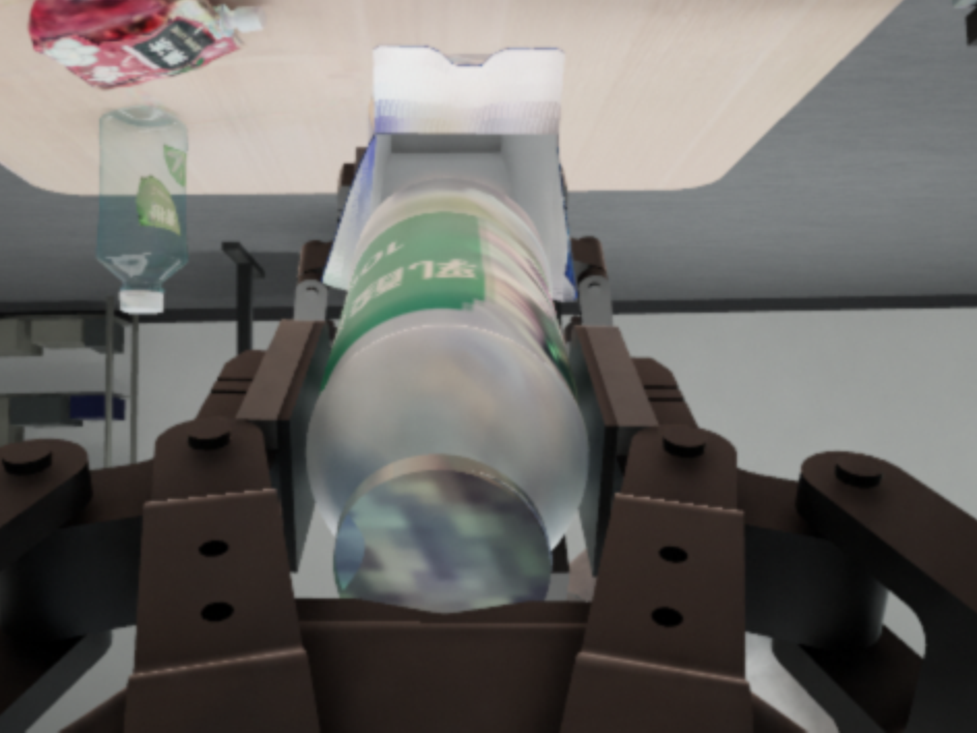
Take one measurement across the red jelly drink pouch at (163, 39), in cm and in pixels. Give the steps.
True span ≈ 12.2 cm
Edges: (31, 39), (240, 39)
Span in pixels = 240 − 31 = 209 px
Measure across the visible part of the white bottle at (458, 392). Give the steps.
True span ≈ 3.7 cm
Edges: (312, 414), (572, 376)
Span in pixels = √((572 − 312)² + (414 − 376)²) = 263 px
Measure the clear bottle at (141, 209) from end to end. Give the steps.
True span ≈ 14.2 cm
Edges: (141, 106), (141, 289)
Span in pixels = 289 − 106 = 183 px
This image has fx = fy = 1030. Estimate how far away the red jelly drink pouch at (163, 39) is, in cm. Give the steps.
Distance from the camera = focal length × true span ÷ span in pixels = 1030 × 12.2 ÷ 209 = 60.1 cm
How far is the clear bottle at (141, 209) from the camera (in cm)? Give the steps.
Distance from the camera = focal length × true span ÷ span in pixels = 1030 × 14.2 ÷ 183 = 79.9 cm
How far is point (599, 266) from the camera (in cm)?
39.4
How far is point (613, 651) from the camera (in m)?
0.077
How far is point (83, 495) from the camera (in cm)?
11.1
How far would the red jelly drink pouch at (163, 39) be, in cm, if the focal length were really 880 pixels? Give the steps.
Distance from the camera = focal length × true span ÷ span in pixels = 880 × 12.2 ÷ 209 = 51.4 cm
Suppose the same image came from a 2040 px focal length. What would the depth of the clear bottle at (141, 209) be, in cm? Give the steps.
Distance from the camera = focal length × true span ÷ span in pixels = 2040 × 14.2 ÷ 183 = 158.3 cm
